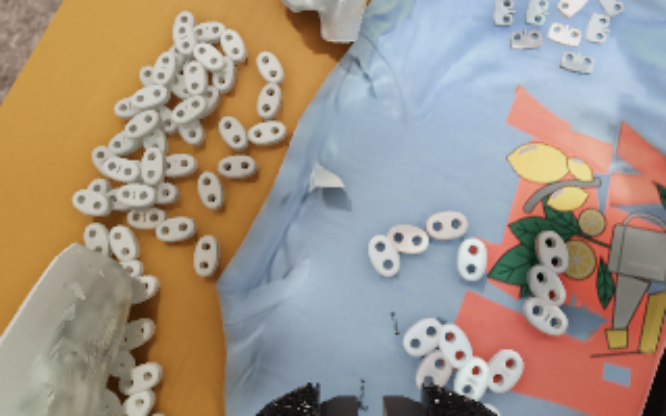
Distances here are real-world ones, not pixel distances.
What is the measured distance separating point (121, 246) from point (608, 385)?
269 millimetres

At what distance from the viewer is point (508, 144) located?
0.232m

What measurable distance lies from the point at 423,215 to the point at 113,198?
0.592 feet

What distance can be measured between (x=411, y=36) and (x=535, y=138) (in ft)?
0.311

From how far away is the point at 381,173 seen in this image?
23.8cm

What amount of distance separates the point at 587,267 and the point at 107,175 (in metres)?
0.274

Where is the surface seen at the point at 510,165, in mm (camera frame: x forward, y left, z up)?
(231, -102, 25)

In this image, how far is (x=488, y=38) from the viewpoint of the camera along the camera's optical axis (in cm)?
23.8

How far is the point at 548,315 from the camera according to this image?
0.219 metres

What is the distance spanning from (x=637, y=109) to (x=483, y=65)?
0.295ft

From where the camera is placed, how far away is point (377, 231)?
9.23 inches

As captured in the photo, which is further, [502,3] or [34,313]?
[502,3]

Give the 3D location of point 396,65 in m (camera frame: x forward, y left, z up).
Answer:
(0.241, -0.039, 0.086)

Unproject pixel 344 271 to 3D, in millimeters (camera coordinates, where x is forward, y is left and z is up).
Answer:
(234, -7, -33)

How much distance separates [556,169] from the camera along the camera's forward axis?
22.8cm

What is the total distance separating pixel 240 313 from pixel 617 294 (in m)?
0.199

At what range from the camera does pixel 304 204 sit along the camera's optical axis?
0.237 meters

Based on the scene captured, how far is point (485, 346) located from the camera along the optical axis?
0.735ft

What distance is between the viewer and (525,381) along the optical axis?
0.724 feet
